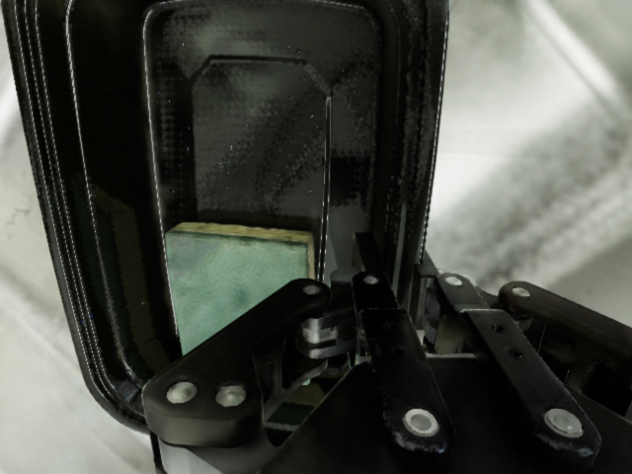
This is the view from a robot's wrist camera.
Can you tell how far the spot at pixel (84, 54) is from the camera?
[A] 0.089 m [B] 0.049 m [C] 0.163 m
[C] 0.163 m
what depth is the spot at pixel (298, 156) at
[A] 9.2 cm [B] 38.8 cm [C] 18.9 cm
[C] 18.9 cm
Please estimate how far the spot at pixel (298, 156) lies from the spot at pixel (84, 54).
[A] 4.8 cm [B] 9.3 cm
[B] 9.3 cm
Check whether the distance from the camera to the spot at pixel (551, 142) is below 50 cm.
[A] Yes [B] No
[A] Yes
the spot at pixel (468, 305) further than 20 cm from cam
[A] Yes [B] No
[B] No
